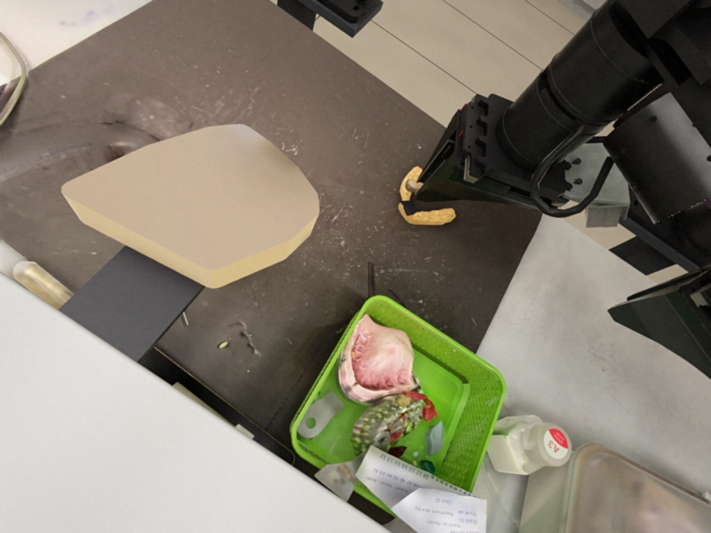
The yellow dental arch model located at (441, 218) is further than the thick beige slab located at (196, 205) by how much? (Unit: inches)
10
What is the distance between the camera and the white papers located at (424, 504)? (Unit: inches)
10
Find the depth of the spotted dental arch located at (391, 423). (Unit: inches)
12
